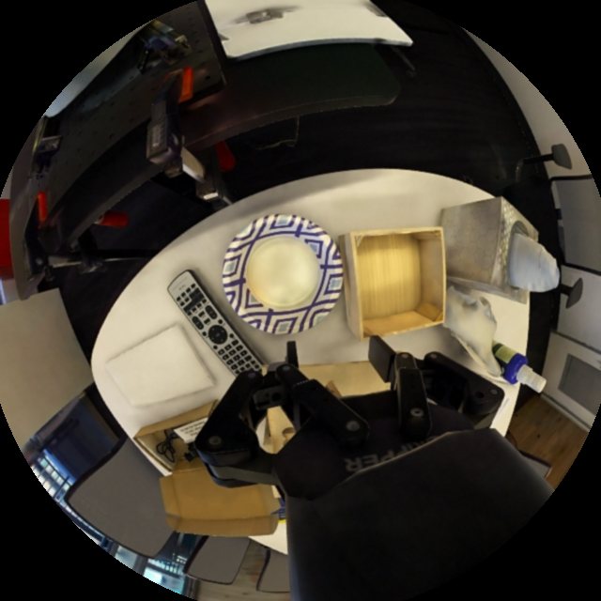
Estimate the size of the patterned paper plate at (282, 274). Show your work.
Actual span ≈ 14.9 cm
Edges: (222, 274), (343, 274)
Span in the image = 343 - 222 = 121 px
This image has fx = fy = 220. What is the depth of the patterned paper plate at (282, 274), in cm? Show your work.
Distance = focal length × actual span / span in the image = 220 × 14.9 / 121 = 27.1 cm
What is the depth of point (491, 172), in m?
0.943
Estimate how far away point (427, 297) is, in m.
0.294
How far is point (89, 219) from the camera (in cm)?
13.6
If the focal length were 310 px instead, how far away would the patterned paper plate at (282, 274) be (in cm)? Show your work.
Distance = focal length × actual span / span in the image = 310 × 14.9 / 121 = 38.2 cm
